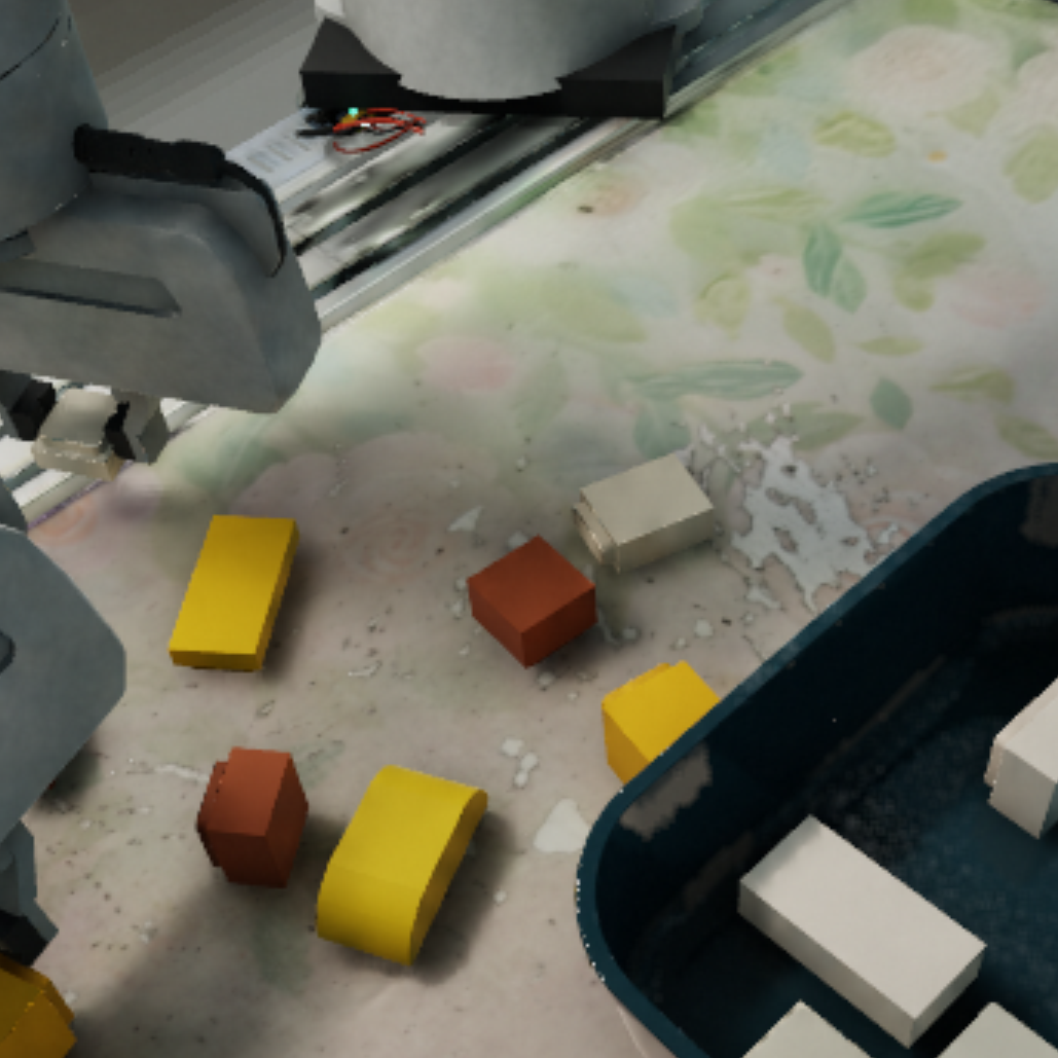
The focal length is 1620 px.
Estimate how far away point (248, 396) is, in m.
0.53
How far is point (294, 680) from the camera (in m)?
0.57
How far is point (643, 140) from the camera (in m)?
0.74
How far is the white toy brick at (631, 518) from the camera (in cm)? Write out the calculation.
Real size ≈ 4.6 cm
Endpoints: (583, 537), (702, 491)
Apparent size = √((702 − 583)² + (537 − 491)²) = 128 px
Depth = focal length × real size ÷ apparent size = 1620 × 4.6 ÷ 128 = 58.2 cm
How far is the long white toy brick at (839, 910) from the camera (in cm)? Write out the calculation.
Real size ≈ 6.6 cm
Endpoints: (768, 853), (952, 1001)
Apparent size = √((952 − 768)² + (1001 − 853)²) = 236 px
Depth = focal length × real size ÷ apparent size = 1620 × 6.6 ÷ 236 = 45.3 cm
